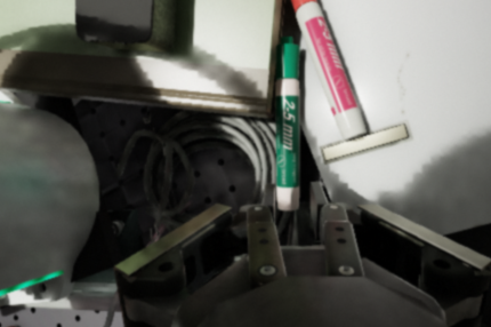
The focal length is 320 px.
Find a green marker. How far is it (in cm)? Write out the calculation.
Location: (284, 194)
Endpoints: (287, 78), (287, 211)
Size in the image = 211 - 78 = 133 px
Actual size ≈ 9.4 cm
Distance = focal length × actual size / size in the image = 320 × 9.4 / 133 = 22.6 cm
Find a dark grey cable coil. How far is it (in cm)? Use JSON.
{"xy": [183, 121], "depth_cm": 27.5}
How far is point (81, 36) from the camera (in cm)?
19.6
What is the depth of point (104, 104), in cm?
30.5
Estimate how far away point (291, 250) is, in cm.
12.6
